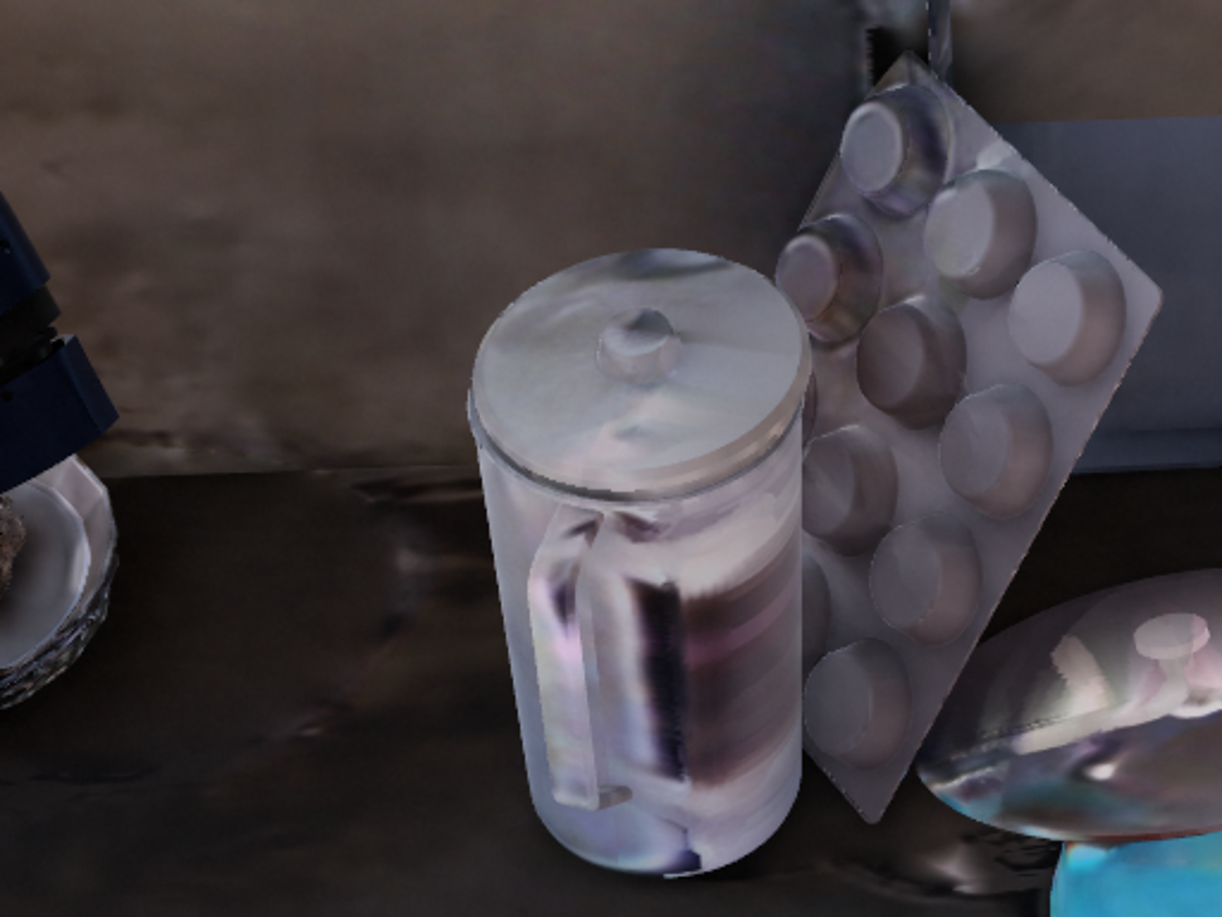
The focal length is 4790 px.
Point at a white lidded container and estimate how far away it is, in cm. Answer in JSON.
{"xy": [659, 715], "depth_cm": 228.0}
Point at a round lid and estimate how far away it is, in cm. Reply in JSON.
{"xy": [659, 407], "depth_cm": 219.8}
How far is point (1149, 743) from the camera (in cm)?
230.6
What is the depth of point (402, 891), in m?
2.372
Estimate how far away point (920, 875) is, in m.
2.359
